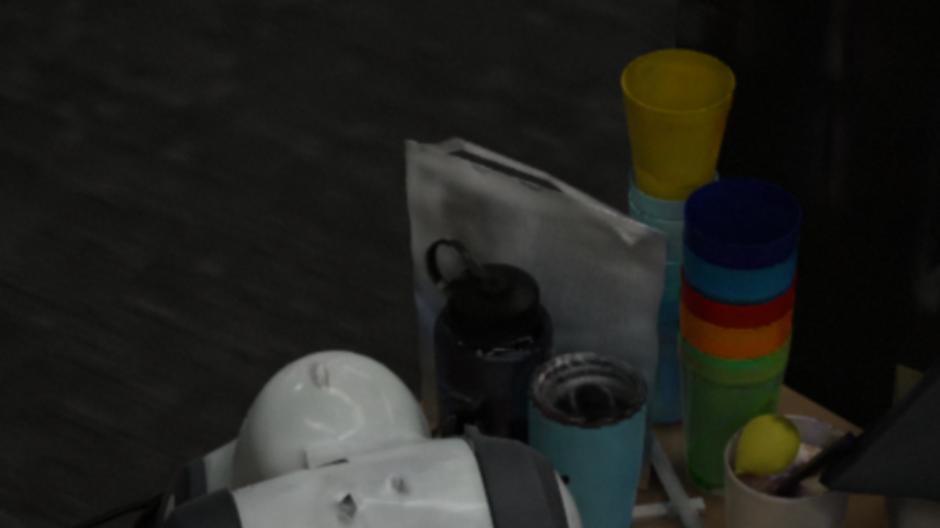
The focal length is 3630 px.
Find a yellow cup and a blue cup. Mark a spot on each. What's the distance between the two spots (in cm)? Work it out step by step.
Yellow cup: pixel (672, 165), depth ≈ 277.9 cm
Blue cup: pixel (711, 286), depth ≈ 274.5 cm
Offset across the image ≈ 9.9 cm
Depth offset = 277.9 - 274.5 = 3.4 cm
Distance = √(offset across the image² + depth offset²) = √(9.9² + 3.4²) = 10.5 cm
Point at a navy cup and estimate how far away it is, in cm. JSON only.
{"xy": [755, 217], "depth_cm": 279.5}
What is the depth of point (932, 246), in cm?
316.7
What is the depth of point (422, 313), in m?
2.888
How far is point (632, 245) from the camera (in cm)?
274.4
